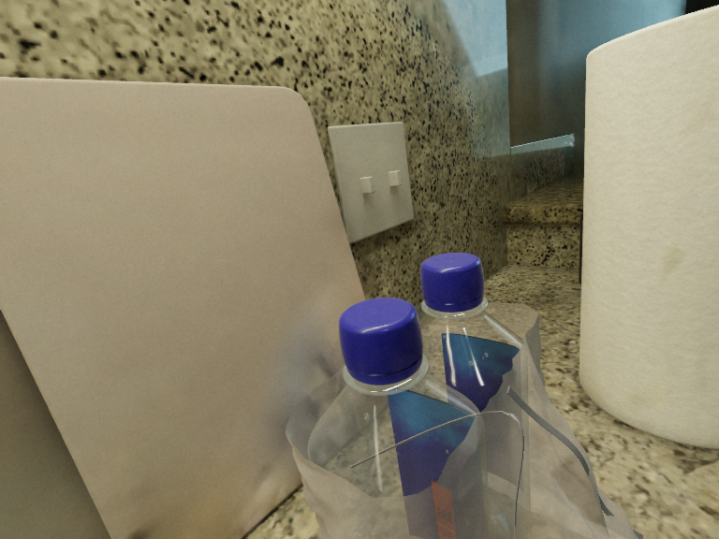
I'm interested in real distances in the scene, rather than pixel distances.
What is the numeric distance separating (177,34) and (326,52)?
13.4 cm

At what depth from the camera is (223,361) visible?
0.237 metres

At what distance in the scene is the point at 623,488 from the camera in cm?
23.2

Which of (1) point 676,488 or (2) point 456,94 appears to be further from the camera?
(2) point 456,94

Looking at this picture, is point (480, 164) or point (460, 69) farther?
point (480, 164)

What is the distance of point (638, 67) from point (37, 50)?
342 mm

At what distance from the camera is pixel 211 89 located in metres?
0.243

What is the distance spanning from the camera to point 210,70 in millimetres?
252

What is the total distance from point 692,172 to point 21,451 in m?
0.406

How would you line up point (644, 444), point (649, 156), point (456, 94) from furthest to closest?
point (456, 94), point (644, 444), point (649, 156)

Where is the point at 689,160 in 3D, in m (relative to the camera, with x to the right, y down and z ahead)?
(0.193, -0.064, 0.205)

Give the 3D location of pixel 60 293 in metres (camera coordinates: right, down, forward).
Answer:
(-0.155, 0.012, 0.182)

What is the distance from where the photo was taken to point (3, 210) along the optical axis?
0.170 meters

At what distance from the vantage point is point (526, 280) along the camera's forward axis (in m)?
0.588

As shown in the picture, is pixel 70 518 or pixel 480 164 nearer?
pixel 70 518

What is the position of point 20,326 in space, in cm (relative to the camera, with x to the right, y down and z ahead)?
(-16.6, 2.8, 17.1)

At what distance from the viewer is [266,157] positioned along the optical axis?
26.9 cm

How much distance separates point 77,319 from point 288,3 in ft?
0.933

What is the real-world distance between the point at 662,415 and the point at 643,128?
20.3 centimetres

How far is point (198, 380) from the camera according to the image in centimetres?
22.6

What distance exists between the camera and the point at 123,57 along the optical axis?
21.5 centimetres

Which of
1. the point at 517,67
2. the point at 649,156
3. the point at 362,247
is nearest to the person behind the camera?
the point at 649,156

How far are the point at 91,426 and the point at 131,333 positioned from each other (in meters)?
0.050
